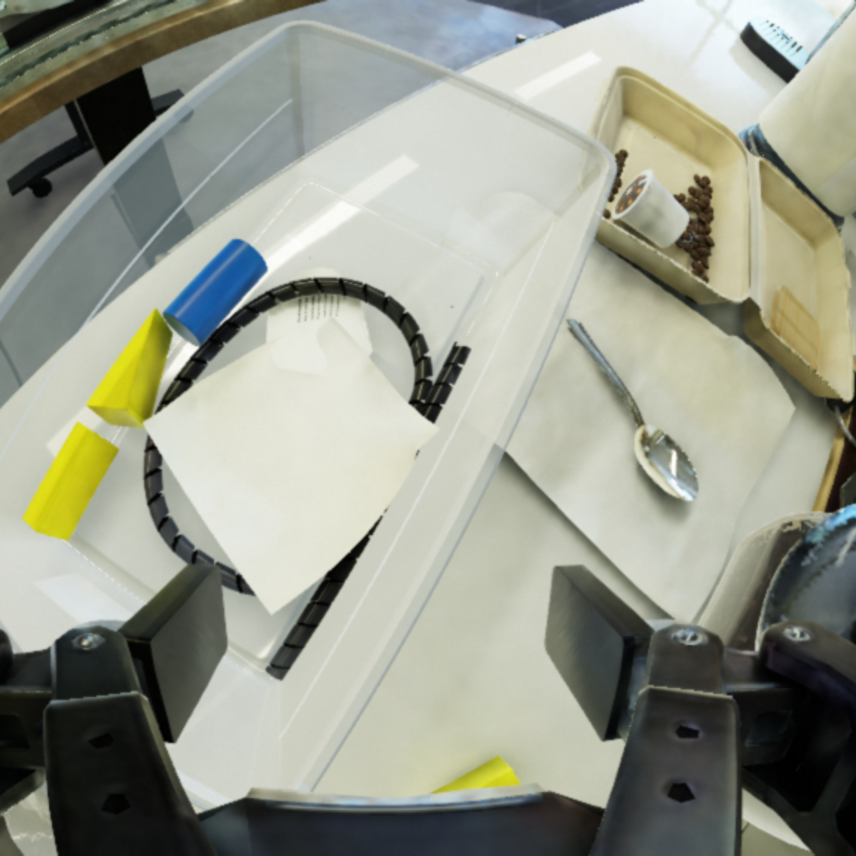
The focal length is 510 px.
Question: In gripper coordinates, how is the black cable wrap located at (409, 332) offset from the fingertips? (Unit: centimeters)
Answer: Travel 1.6 centimetres right, 7.8 centimetres up and 17.4 centimetres forward.

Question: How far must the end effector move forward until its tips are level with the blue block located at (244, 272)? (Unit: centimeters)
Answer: 16.3 centimetres in the pointing direction.

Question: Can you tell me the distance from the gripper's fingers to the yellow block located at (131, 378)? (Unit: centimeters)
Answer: I estimate 18.9 centimetres.

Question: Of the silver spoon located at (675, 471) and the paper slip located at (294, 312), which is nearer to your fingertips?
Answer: Closest is the paper slip.

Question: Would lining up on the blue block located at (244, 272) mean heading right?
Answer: no

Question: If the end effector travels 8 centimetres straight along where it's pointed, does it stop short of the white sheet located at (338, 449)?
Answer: yes

